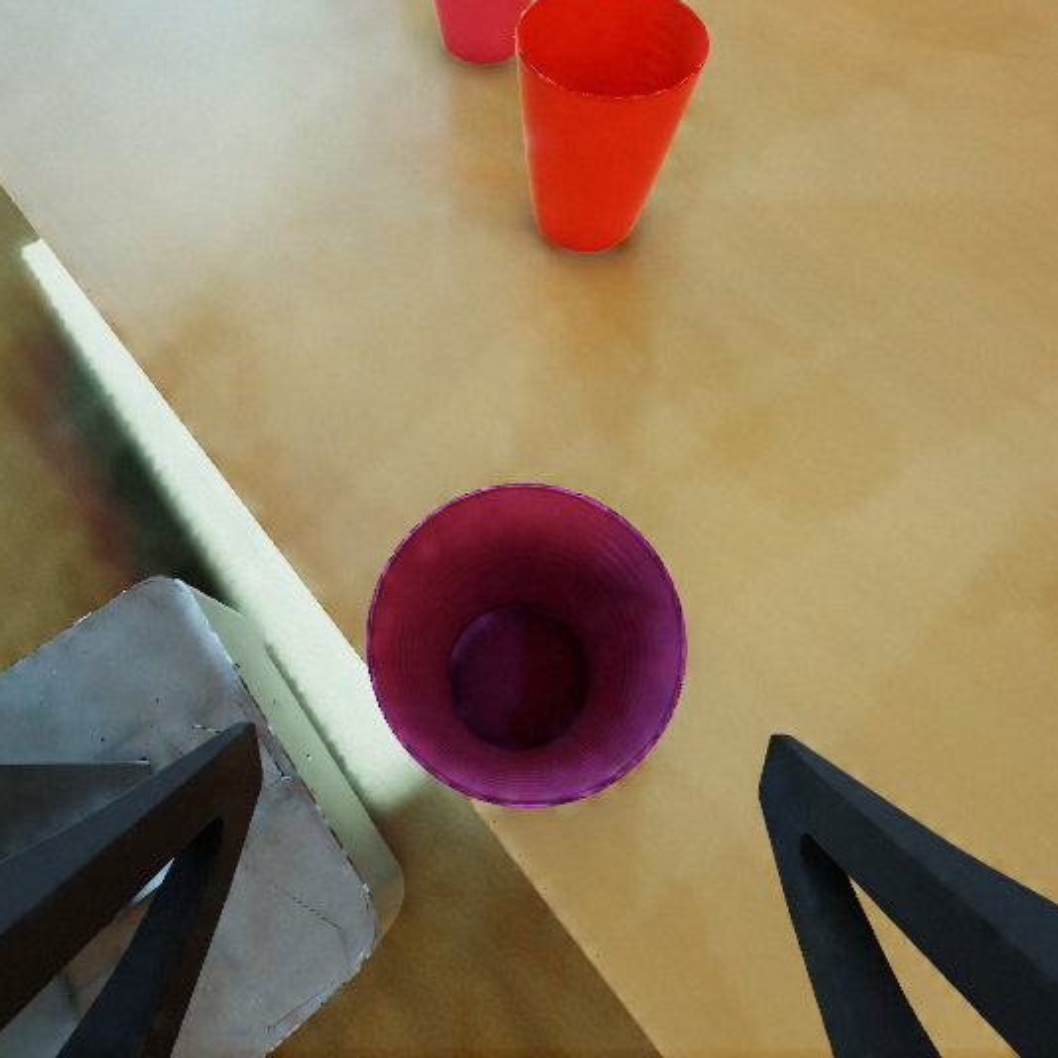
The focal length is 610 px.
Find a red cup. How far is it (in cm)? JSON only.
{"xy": [631, 92], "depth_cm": 28.7}
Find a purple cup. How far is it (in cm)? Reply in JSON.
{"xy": [474, 646], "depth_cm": 22.6}
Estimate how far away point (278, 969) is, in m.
0.59
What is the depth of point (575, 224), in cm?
28.9
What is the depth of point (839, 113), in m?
0.35
